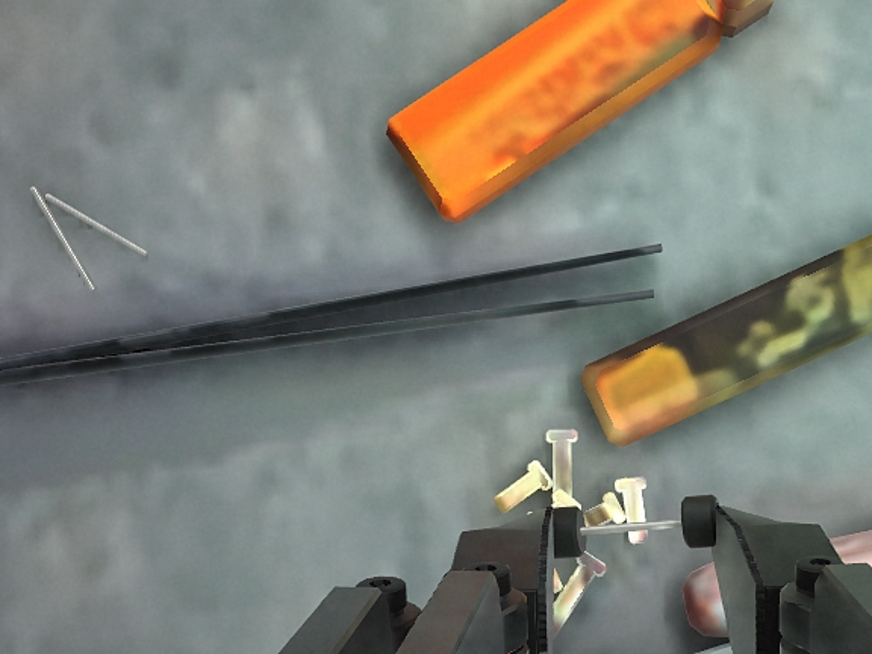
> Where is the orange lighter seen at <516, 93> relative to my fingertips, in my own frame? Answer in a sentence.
It's 2.1 cm to the left, 7.5 cm up and 4.8 cm forward.
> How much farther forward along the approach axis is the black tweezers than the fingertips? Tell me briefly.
Approx. 3.7 cm.
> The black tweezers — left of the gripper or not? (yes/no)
yes
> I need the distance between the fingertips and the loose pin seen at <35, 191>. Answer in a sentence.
The gap is 14.2 cm.
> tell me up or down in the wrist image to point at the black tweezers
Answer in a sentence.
That's a move up.
